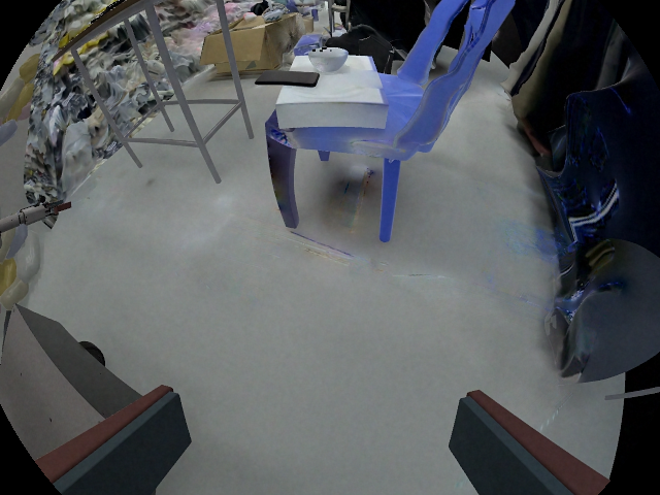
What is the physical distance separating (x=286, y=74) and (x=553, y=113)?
1.45 m

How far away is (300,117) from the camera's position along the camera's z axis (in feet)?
1.40

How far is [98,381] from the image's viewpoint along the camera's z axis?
0.32 metres

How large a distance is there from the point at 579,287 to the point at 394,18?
143.6cm

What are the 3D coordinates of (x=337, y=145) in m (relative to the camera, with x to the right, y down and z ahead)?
(0.015, -0.202, 0.472)

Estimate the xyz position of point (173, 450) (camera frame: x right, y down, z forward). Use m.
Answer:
(-0.043, 0.056, 0.044)

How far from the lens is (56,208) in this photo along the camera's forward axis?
17.24 inches

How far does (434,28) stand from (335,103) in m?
0.41

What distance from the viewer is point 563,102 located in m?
0.71

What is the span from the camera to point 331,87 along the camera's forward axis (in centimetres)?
43.0

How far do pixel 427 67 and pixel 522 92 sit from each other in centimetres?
96.4

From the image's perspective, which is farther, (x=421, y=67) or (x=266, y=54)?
(x=266, y=54)

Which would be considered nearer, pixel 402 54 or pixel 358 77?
pixel 358 77

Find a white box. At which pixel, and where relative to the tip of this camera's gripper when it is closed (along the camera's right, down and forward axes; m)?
[357,98], offset (0.054, -0.327, 0.339)

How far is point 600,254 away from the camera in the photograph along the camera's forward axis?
0.49 metres

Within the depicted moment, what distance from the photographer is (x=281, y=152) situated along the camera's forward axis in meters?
0.54

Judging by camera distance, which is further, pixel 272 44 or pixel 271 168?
pixel 272 44

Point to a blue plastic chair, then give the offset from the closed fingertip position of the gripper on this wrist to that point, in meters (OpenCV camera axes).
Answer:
(403, 93), offset (0.199, -0.460, 0.493)

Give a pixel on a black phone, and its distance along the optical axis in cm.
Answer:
(279,75), 44.5 cm

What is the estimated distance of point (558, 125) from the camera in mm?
855
